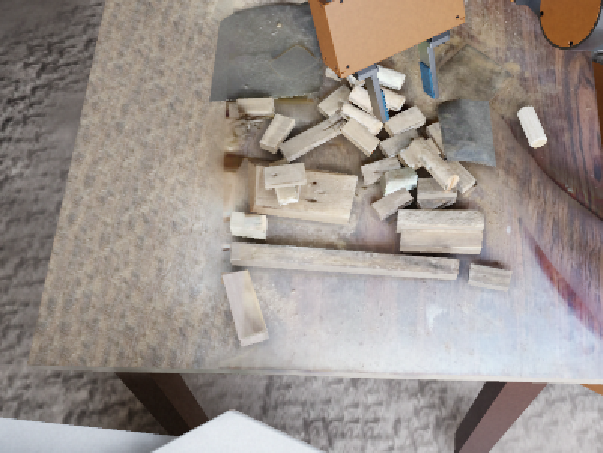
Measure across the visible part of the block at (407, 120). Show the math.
Actual size ≈ 5.0 cm
Edges: (386, 131), (422, 113)
Size in the image = √((422 − 386)² + (131 − 113)²) = 40 px
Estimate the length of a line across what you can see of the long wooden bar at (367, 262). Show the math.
Actual size ≈ 25.8 cm
Edges: (230, 253), (458, 269)
Size in the image = √((458 − 230)² + (269 − 253)²) = 229 px
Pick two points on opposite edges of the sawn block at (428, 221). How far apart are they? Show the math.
Actual size ≈ 9.9 cm
Edges: (397, 221), (484, 221)
Size in the image = 484 − 397 = 87 px
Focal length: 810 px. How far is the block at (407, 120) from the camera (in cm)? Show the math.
Depth = focal length × actual size / size in the image = 810 × 5.0 / 40 = 101.2 cm
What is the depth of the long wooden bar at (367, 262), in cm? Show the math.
Depth = focal length × actual size / size in the image = 810 × 25.8 / 229 = 91.3 cm
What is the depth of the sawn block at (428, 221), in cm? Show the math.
Depth = focal length × actual size / size in the image = 810 × 9.9 / 87 = 92.2 cm
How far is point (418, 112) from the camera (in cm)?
100.0
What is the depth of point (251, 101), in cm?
101.5
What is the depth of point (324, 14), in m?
0.820
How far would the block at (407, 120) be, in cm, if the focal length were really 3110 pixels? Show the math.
Depth = focal length × actual size / size in the image = 3110 × 5.0 / 40 = 388.8 cm
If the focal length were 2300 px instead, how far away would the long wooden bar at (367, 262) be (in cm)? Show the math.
Depth = focal length × actual size / size in the image = 2300 × 25.8 / 229 = 259.1 cm
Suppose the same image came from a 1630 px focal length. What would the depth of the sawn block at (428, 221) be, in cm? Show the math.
Depth = focal length × actual size / size in the image = 1630 × 9.9 / 87 = 185.5 cm
